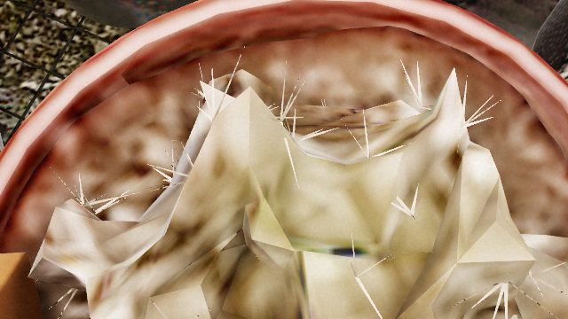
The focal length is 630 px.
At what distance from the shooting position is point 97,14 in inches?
6.88

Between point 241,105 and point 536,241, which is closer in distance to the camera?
point 241,105

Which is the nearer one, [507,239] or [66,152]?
[507,239]

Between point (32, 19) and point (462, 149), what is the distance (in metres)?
1.02

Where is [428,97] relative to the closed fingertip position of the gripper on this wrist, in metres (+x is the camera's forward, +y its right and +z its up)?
(0.003, 0.014, 0.020)

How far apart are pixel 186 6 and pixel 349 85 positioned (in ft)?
0.07

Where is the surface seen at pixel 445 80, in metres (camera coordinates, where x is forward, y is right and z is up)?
(0.071, 0.018, 0.009)

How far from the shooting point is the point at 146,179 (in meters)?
0.07

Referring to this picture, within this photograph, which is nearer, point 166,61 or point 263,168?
point 263,168

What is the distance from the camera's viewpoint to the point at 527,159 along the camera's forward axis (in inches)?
2.96

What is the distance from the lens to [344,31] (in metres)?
0.07

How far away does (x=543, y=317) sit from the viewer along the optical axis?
5.7cm

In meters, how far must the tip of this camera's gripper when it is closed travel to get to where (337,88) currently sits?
0.02

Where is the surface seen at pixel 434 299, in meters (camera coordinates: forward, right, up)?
(0.045, 0.011, -0.010)

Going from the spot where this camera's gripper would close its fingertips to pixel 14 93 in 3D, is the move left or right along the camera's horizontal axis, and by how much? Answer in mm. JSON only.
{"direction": "left", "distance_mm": 404}

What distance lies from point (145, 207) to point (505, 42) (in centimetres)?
4.5

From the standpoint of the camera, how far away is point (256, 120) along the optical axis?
4.6 centimetres

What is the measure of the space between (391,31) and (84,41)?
95.6cm

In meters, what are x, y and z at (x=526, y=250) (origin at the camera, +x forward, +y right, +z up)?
(0.045, 0.017, -0.007)

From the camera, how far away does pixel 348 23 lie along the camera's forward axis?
0.07 metres

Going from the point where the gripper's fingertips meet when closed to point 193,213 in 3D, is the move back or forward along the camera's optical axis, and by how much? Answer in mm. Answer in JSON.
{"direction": "back", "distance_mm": 19}

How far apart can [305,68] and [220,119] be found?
33 mm

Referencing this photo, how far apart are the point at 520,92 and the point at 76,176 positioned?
0.05m

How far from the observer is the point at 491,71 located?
0.07 m

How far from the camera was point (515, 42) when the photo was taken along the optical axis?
71 mm
